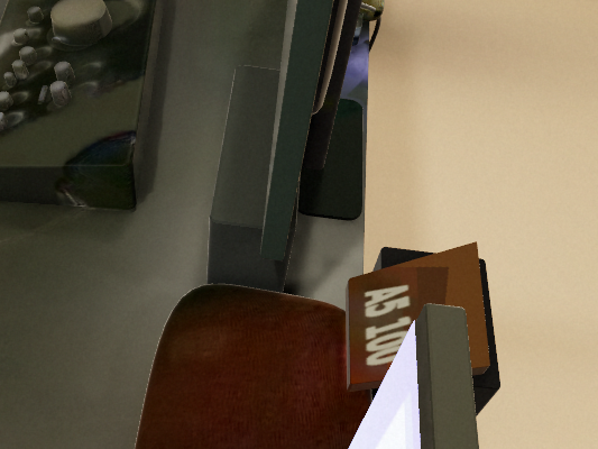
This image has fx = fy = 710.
Query: Compute the depth of the black audio mixer near (93, 115) in camera coordinates.
Result: 615 millimeters
Query: Can you estimate how far the black audio mixer near (93, 115) is from the spot at (496, 228)?
Result: 1258 millimeters
Query: From where the camera sits, does the spot at (275, 29) lie nearer than the spot at (123, 342)? Reply YES or NO.
Result: NO
Query: Which has the lower depth value, the spot at (325, 76) or the spot at (64, 339)?
Result: The spot at (325, 76)
Query: please estimate depth for the spot at (56, 330)
Result: 550 millimeters
Query: Compare the depth of the spot at (496, 228) and the spot at (315, 367). Which is farther?
Result: The spot at (496, 228)
Query: How far is the spot at (315, 367) located from the spot at (56, 330)?
Result: 207 millimeters
